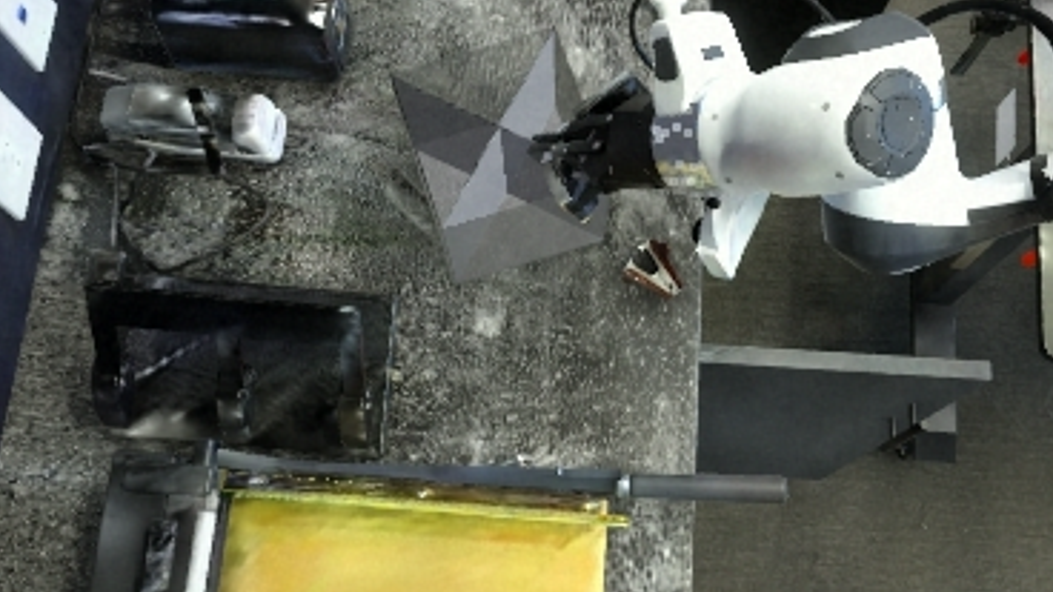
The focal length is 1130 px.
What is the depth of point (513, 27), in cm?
115.7
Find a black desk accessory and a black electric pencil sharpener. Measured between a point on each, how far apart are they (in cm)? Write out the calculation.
Black desk accessory: at (284, 387), depth ≈ 102.4 cm
Black electric pencil sharpener: at (193, 15), depth ≈ 104.2 cm
Offset in the image plane ≈ 35.2 cm
Depth offset = 104.2 − 102.4 = 1.8 cm
Distance = √(offset in the image plane² + depth offset²) = √(35.2² + 1.8²) = 35.2 cm
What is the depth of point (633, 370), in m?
1.06
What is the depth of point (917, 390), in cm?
116.6
